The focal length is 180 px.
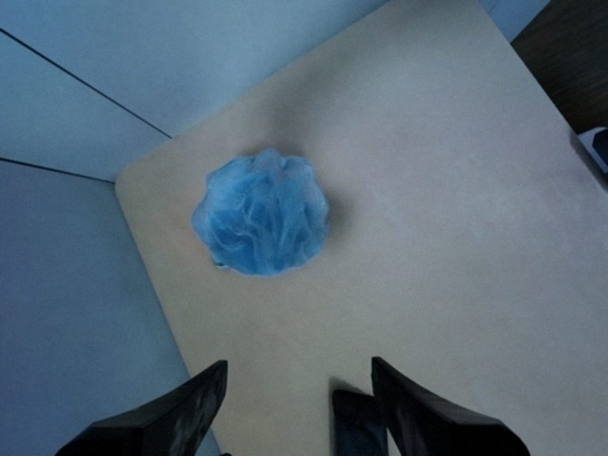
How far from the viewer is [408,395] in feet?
0.270

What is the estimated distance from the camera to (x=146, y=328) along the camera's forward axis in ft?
0.812

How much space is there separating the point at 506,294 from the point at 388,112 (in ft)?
0.913

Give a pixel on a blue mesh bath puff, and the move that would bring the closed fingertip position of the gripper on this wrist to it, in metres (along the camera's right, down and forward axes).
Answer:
(248, 196), offset (-0.046, -0.131, 0.033)

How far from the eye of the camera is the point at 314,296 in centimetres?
24.6

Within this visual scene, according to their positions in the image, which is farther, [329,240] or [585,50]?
[585,50]

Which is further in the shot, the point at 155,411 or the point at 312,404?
the point at 312,404

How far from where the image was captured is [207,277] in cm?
26.7

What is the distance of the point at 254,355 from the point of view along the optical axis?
25.2 centimetres

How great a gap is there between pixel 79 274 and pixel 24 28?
0.236m

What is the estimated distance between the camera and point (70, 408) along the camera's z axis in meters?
0.163

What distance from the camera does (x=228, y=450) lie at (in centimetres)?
25.0

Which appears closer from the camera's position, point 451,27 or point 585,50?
point 451,27

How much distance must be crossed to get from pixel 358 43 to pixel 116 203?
0.462 metres

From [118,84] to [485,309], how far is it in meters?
0.515

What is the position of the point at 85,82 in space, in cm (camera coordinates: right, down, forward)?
(-23.4, -15.6, 18.9)

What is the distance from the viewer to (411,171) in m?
0.238

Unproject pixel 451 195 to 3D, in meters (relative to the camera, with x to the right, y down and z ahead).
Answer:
(0.193, -0.043, 0.230)
